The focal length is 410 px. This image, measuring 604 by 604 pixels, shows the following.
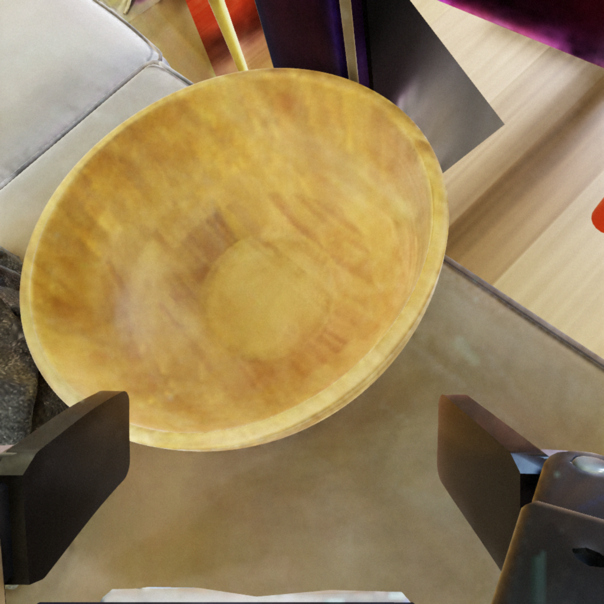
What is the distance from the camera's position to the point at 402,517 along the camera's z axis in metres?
0.28

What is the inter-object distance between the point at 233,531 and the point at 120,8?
1062mm

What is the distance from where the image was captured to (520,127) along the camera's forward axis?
96.8 cm

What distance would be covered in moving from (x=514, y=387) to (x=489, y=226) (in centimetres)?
66.8

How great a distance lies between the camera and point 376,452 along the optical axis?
303mm

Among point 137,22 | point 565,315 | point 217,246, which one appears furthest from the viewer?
point 137,22

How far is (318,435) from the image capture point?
1.040 feet

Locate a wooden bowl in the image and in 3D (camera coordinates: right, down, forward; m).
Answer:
[324,189], at (0.020, -0.098, 0.357)

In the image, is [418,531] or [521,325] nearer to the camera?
[418,531]

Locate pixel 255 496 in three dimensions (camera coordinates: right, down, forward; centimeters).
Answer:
(-3.5, 14.7, 31.0)

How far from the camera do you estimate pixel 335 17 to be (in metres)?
0.27

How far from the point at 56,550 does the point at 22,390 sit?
27.6 cm

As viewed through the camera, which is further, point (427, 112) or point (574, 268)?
point (574, 268)

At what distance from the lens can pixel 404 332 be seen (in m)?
0.20

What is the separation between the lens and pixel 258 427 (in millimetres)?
200

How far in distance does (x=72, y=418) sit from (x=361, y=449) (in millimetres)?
258

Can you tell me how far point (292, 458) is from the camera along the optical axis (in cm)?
31.5

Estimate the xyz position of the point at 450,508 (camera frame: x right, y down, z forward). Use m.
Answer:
(0.101, 0.140, 0.279)
